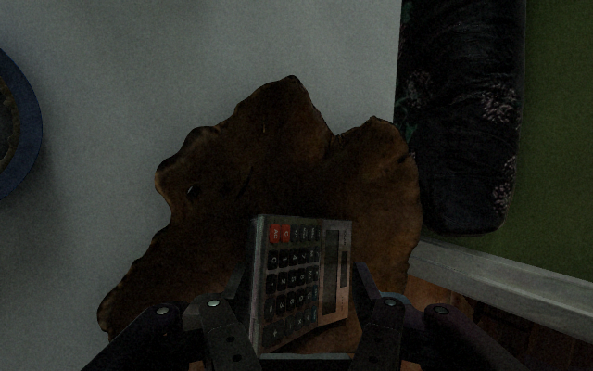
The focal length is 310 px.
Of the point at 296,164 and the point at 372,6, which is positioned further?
the point at 372,6

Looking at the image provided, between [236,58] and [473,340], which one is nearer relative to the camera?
[473,340]

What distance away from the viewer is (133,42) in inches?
7.62

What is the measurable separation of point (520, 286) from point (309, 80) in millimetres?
766

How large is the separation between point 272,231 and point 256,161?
0.053 meters

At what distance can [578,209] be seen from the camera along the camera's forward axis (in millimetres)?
676

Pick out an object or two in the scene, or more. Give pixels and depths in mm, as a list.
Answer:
- blue tape roll [18, 167]: 148 mm

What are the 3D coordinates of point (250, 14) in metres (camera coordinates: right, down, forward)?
(-0.036, -0.133, 0.242)

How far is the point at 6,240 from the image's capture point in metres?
0.169

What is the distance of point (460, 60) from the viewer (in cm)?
68.5

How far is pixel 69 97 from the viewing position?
17.7 cm

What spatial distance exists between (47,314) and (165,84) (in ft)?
0.520

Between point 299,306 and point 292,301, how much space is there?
0.54 inches

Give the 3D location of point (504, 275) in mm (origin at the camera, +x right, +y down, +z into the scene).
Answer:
(510, 219, 762)

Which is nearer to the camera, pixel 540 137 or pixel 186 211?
pixel 186 211

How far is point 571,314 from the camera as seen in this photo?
26.09 inches

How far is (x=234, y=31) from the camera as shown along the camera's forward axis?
0.235 metres

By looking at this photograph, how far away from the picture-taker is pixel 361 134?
0.271 m
